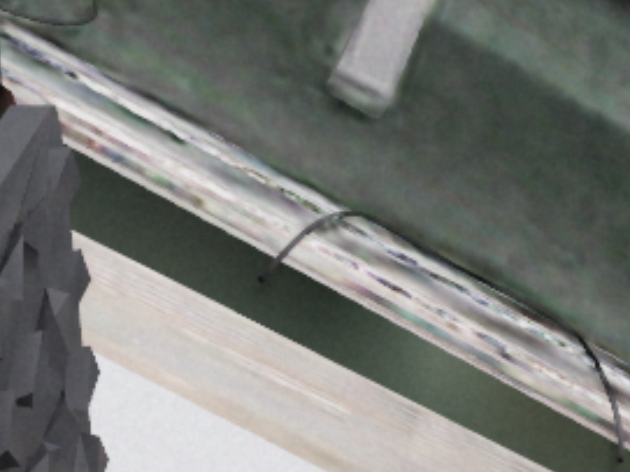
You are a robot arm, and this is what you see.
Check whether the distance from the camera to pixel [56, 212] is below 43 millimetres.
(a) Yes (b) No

(b) No

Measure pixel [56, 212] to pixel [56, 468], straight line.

12 millimetres

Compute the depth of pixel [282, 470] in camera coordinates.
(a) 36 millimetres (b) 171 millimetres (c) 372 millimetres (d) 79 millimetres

(c) 372 millimetres

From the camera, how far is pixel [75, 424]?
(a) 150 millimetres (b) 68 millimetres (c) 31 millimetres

(b) 68 millimetres

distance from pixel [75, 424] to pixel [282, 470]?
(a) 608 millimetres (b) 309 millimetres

(b) 309 millimetres

